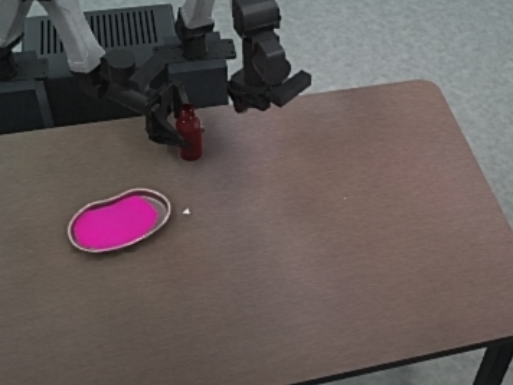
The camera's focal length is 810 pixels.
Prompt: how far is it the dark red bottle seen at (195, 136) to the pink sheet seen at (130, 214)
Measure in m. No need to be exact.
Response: 0.2m

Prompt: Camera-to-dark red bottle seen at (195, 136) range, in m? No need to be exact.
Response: 1.7m

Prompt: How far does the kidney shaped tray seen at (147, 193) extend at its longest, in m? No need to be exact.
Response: 0.2m

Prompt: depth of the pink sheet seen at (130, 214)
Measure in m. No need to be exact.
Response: 1.6m

